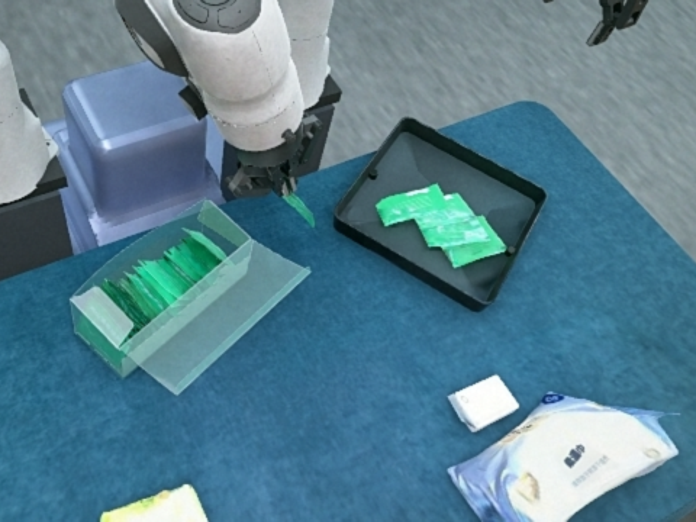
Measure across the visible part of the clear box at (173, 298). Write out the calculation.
Actual size ≈ 25.8 cm
Edges: (104, 363), (246, 232)
Apparent size = sqrt((246 - 104)^2 + (363 - 232)^2) = 193 px
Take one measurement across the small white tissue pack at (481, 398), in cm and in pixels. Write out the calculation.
Actual size ≈ 5.5 cm
Edges: (474, 384), (493, 421)
Apparent size = sqrt((493 - 474)^2 + (421 - 384)^2) = 42 px
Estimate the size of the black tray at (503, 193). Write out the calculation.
Actual size ≈ 27.9 cm
Edges: (363, 167), (517, 255)
Apparent size = sqrt((517 - 363)^2 + (255 - 167)^2) = 177 px
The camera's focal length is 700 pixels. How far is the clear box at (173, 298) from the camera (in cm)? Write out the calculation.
Distance = focal length * actual size / apparent size = 700 * 25.8 / 193 = 93.6 cm
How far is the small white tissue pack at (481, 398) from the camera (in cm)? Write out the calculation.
Distance = focal length * actual size / apparent size = 700 * 5.5 / 42 = 91.7 cm
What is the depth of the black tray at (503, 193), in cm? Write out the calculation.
Distance = focal length * actual size / apparent size = 700 * 27.9 / 177 = 110.3 cm
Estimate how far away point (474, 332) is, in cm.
102.6
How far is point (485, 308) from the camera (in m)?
1.028
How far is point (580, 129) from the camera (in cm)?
235.8
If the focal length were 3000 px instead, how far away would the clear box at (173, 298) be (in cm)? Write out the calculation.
Distance = focal length * actual size / apparent size = 3000 * 25.8 / 193 = 401.0 cm
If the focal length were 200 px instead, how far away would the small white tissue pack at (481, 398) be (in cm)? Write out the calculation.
Distance = focal length * actual size / apparent size = 200 * 5.5 / 42 = 26.2 cm
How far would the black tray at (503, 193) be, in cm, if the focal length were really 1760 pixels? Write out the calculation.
Distance = focal length * actual size / apparent size = 1760 * 27.9 / 177 = 277.4 cm
